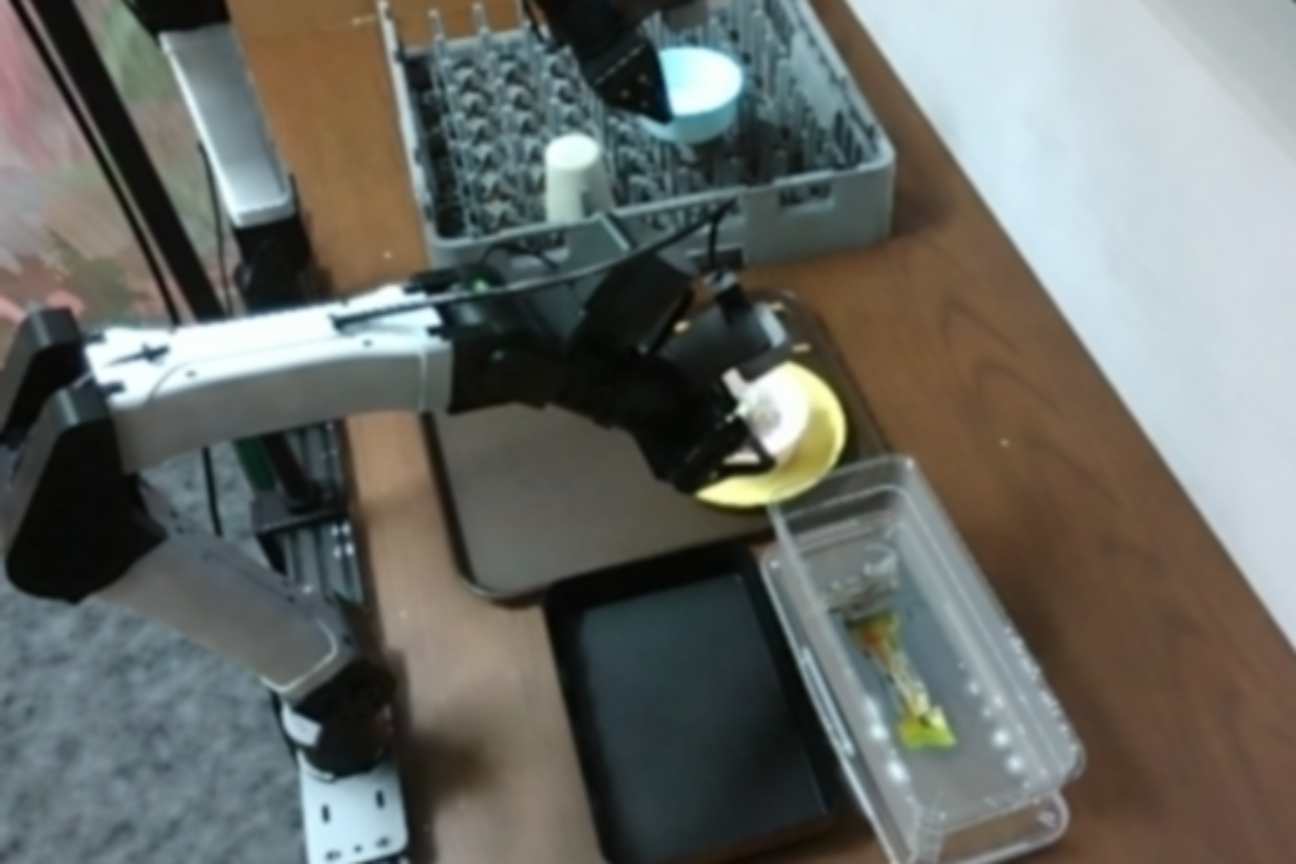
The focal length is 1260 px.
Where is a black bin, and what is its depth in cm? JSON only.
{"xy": [684, 679], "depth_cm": 104.8}
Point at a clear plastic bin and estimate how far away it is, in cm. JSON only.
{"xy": [879, 489], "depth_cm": 108.6}
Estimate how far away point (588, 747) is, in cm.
100.8
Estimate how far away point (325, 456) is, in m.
1.175
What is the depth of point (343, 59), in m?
1.605
